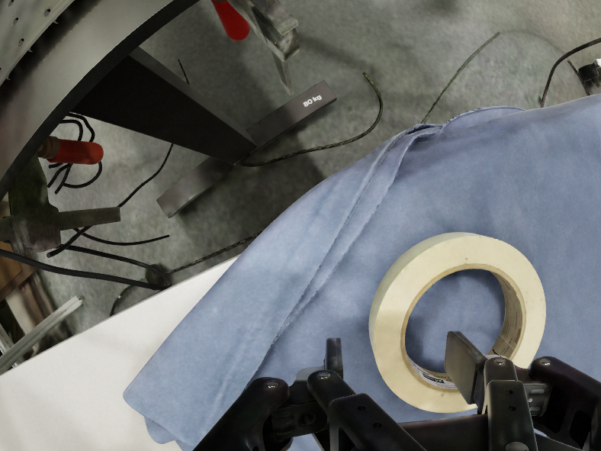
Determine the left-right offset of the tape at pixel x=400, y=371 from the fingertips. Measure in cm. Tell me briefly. About 0.9 centimeters right.
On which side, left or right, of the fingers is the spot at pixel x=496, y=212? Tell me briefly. Right, judging by the image.
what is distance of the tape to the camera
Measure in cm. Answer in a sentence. It's roughly 18.7 centimeters from the lens.
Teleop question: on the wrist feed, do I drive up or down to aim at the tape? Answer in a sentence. Move down in the image.
